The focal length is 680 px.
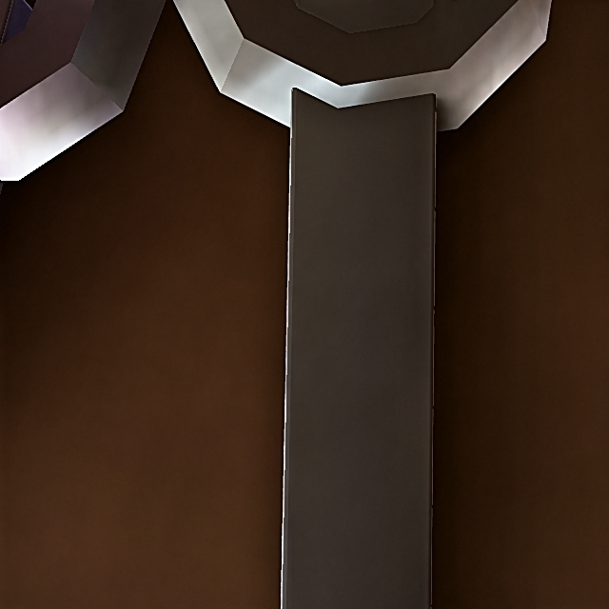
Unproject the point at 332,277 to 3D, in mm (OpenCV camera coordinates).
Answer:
(5, -5, 115)

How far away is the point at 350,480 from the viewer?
11.3 cm

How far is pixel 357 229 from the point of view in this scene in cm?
11.5

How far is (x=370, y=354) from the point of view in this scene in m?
0.114

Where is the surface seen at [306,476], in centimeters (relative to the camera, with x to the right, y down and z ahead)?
(0.0, 2.9, 11.3)

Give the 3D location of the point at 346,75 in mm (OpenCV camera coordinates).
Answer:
(7, -38, 114)

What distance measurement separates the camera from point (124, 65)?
12.2cm

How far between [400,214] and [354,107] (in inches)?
0.79

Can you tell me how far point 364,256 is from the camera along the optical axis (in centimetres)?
11.5

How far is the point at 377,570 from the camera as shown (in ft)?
0.369

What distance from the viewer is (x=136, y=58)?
4.86 inches

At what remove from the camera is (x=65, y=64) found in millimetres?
114

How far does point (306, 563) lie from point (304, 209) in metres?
0.059

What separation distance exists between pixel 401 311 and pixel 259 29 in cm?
5.3

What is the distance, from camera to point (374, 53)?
0.377 ft

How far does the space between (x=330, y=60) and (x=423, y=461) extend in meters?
0.069

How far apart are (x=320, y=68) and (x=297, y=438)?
2.43 inches

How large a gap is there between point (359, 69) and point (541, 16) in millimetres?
36
